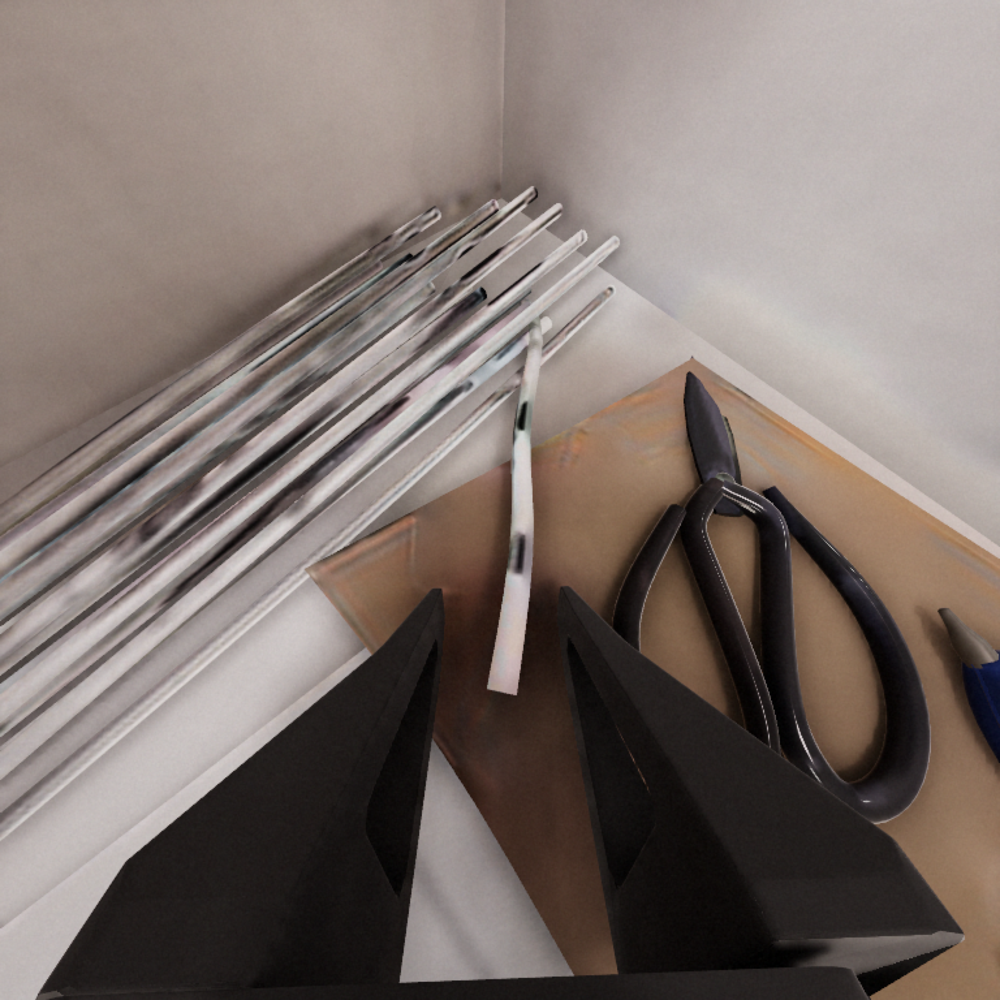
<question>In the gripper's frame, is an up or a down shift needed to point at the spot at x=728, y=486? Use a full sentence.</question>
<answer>In the gripper frame, the vertical direction toward the spot at x=728, y=486 is up.</answer>
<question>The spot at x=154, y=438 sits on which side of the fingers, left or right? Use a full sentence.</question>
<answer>With the gripper as reference, the spot at x=154, y=438 sits to the left.</answer>
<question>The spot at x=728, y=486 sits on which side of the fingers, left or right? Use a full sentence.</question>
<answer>With the gripper as reference, the spot at x=728, y=486 sits to the right.</answer>
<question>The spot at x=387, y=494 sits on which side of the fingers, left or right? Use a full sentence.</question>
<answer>With the gripper as reference, the spot at x=387, y=494 sits to the left.</answer>
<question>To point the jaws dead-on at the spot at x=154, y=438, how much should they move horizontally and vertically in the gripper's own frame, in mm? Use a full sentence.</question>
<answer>To center the spot at x=154, y=438 on the tool axis, the gripper moves 142 millimeters to the left and 36 millimeters up.</answer>
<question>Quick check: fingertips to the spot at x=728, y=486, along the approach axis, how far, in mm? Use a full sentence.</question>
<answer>For the fingertips to be even with the spot at x=728, y=486, the arm must advance 27 millimeters.</answer>
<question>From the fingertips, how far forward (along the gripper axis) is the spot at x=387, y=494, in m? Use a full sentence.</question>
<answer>The fingertips would draw level with the spot at x=387, y=494 after a forward move of 0.046 meters.</answer>
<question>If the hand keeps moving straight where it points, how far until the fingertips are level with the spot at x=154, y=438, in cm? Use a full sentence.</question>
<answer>Counting only the direction the gripper points, the spot at x=154, y=438 is ahead of the jaw tips by 5.9 centimeters.</answer>
